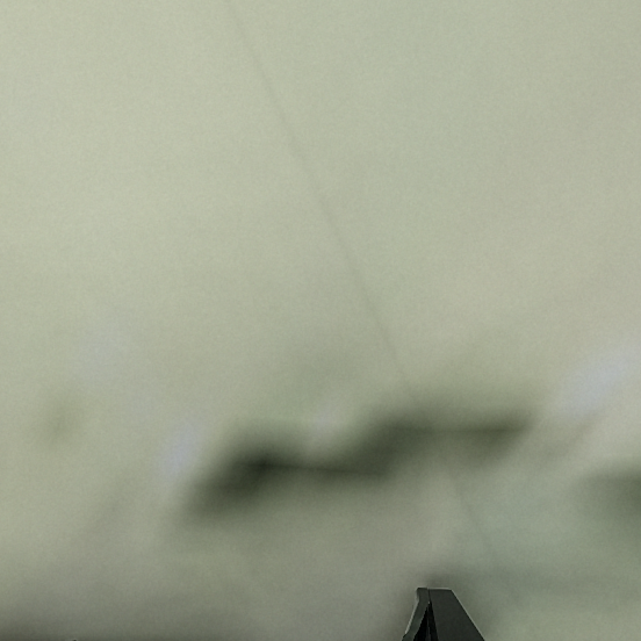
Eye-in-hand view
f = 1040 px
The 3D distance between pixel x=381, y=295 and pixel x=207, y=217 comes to 1.6 centimeters.
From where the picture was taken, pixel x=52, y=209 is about 7.1 centimeters away.
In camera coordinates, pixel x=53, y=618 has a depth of 8.4 centimeters.
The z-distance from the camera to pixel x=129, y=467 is 8.1 centimeters.
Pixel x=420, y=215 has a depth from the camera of 7.8 centimeters.
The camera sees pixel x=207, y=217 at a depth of 7.6 centimeters.
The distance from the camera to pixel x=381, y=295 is 8.4 centimeters.
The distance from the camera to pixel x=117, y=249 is 7.4 centimeters.
